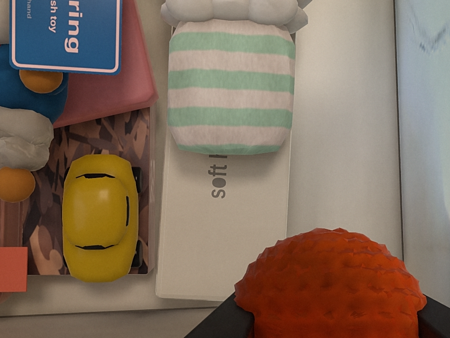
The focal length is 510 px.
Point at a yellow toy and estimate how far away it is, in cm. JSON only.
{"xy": [97, 216], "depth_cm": 20.3}
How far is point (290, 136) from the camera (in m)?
0.225
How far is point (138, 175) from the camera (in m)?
0.220
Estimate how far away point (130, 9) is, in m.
0.216
